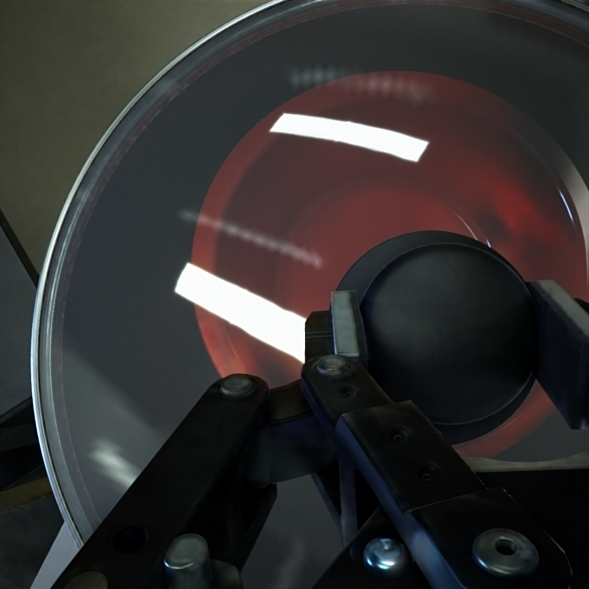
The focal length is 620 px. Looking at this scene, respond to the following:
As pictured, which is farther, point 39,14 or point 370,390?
point 39,14

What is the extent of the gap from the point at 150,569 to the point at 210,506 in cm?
1.7

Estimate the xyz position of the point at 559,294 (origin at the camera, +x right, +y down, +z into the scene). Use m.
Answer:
(0.063, 0.000, 0.148)

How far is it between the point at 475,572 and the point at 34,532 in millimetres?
1333

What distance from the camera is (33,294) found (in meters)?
0.34

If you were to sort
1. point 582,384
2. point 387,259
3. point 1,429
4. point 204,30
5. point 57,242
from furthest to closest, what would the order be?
point 204,30, point 1,429, point 57,242, point 387,259, point 582,384

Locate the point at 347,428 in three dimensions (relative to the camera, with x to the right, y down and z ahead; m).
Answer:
(0.008, 0.020, 0.095)

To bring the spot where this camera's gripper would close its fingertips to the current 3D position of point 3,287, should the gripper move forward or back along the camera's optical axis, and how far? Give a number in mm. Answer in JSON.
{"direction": "forward", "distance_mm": 173}

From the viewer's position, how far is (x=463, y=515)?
7.3cm

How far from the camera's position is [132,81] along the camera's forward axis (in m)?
1.31

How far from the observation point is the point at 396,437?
0.303 ft

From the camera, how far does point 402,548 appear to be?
3.15 inches

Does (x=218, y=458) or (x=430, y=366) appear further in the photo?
(x=430, y=366)

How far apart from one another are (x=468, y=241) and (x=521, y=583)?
0.12m

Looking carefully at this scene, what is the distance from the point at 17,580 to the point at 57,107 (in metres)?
0.96

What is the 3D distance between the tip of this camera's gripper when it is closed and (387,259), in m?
0.02

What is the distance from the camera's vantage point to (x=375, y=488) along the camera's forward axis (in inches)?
3.40

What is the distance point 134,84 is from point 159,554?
4.469 ft

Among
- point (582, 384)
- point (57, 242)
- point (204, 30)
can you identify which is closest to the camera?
point (582, 384)

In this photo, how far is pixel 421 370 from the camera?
14.6 cm

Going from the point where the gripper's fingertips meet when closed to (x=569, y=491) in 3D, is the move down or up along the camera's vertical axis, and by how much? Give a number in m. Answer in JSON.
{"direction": "down", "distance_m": 0.022}

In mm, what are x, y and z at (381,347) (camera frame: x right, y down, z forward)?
(21, 13, 149)

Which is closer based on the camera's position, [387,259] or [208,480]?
[208,480]

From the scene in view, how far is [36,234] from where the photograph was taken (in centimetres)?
128.3

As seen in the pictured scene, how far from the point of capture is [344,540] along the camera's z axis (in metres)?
0.11

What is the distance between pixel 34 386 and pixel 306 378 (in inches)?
4.57

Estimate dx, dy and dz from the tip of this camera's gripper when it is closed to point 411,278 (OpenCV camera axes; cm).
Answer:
(-0.9, -1.0, -1.8)
